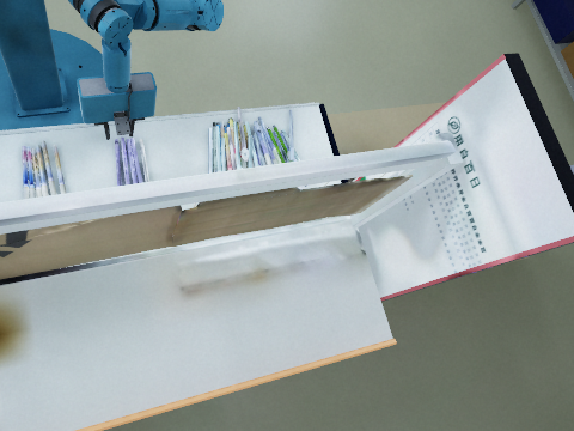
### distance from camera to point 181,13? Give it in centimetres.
88.2 cm.

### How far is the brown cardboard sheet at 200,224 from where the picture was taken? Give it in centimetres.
85.8 cm.

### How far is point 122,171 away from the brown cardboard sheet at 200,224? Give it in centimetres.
30.2 cm.

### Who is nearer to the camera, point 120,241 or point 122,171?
Point 120,241.

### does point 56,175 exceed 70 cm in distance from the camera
Yes.

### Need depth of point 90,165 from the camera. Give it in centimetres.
102.3 cm.

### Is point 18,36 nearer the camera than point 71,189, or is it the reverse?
Point 71,189.

